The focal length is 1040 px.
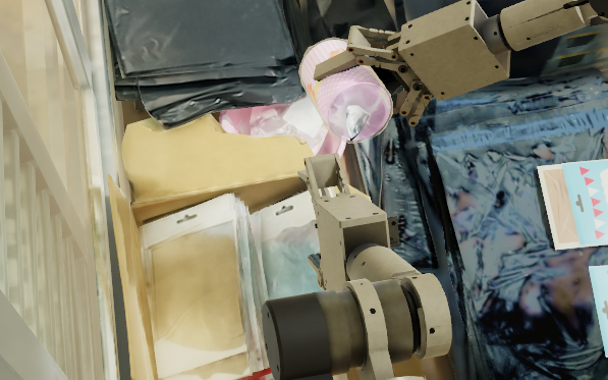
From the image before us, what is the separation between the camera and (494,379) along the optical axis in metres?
1.368

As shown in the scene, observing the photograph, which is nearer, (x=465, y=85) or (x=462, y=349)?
(x=465, y=85)

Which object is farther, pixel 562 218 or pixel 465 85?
pixel 562 218

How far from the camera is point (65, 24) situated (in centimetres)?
119.1

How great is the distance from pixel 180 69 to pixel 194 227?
0.728 feet

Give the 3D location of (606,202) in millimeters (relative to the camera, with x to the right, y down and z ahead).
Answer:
(423, 17, 1453)

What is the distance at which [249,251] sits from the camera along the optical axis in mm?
1345

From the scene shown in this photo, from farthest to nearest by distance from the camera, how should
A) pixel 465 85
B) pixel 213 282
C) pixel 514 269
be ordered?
pixel 514 269
pixel 213 282
pixel 465 85

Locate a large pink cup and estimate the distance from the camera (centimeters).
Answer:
[367, 102], 107.4 centimeters

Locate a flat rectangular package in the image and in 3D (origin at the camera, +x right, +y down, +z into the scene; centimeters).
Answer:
(204, 268), at (-12.9, 10.1, 133.7)

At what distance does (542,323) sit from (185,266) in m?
0.483

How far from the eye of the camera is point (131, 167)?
1.375 meters

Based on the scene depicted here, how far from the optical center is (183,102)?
4.613 feet

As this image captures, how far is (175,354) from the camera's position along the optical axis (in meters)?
1.306

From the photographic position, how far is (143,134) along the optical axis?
55.37 inches

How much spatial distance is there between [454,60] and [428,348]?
0.411 meters

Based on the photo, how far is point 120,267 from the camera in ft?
3.928

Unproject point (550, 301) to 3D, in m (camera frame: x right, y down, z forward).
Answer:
(0.334, 0.150, 1.407)

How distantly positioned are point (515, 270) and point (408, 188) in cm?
18.8
